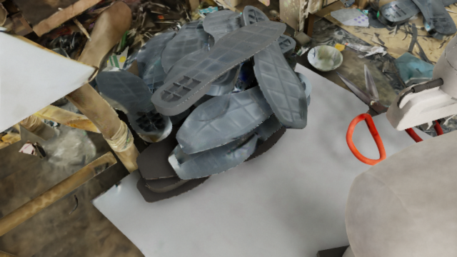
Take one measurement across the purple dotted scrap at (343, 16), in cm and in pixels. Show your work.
Actual size ≈ 9.7 cm
Edge pixels: (330, 15), (367, 18)
Size in pixels = √((367 - 330)² + (18 - 15)²) = 37 px
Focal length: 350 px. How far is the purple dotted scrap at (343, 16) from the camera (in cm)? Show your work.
Depth = focal length × actual size / size in pixels = 350 × 9.7 / 37 = 91.8 cm
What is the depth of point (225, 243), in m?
0.591
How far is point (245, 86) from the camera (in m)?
0.631
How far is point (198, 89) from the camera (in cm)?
48.5
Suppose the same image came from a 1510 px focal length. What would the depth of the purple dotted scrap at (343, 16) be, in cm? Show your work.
Depth = focal length × actual size / size in pixels = 1510 × 9.7 / 37 = 395.9 cm
